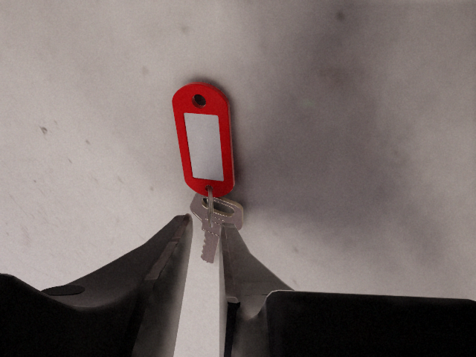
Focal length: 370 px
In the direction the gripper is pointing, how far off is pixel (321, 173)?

Approx. 0.6cm

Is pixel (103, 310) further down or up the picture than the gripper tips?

Down

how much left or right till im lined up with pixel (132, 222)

Left by 4.6cm

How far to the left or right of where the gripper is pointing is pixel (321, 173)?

Right by 4.3cm

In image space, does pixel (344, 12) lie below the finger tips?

No

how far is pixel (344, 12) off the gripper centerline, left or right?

Right by 4.2cm

